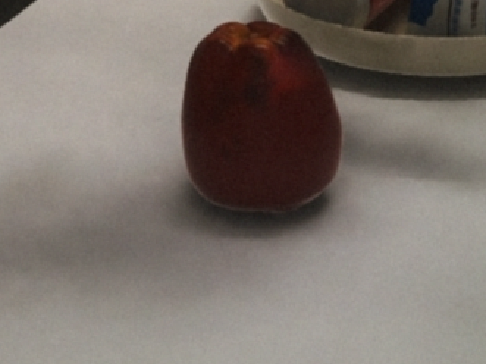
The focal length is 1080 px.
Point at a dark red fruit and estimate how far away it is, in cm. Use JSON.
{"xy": [245, 113], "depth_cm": 46.5}
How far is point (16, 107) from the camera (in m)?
0.59
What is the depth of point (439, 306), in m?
0.43
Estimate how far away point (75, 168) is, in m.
0.53
